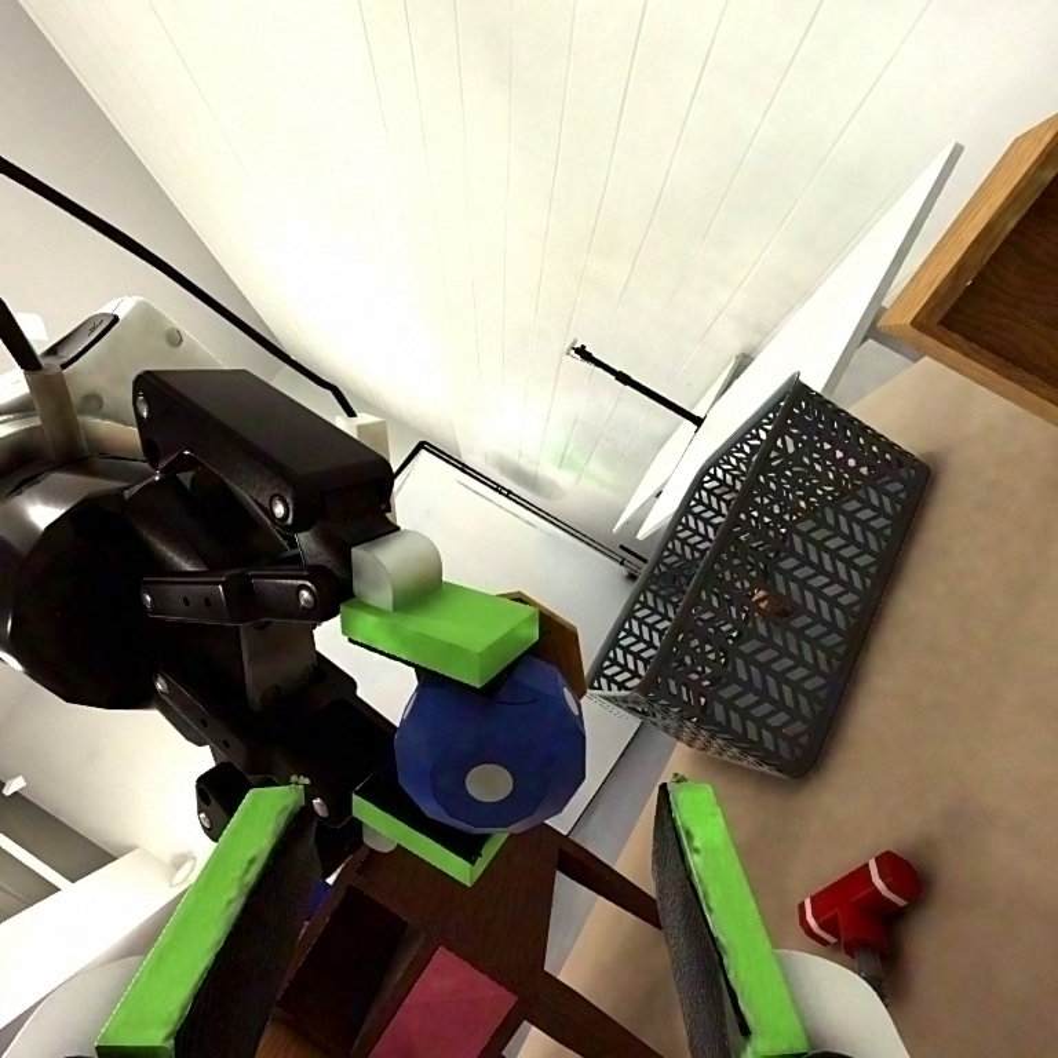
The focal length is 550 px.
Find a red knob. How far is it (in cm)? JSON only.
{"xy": [871, 890], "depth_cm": 25.9}
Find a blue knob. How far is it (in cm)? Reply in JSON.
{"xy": [537, 748], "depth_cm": 10.3}
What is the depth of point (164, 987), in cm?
6.1
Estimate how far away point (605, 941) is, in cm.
51.3
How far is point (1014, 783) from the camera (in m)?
0.24
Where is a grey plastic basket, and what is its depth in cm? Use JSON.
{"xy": [758, 726], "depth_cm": 37.4}
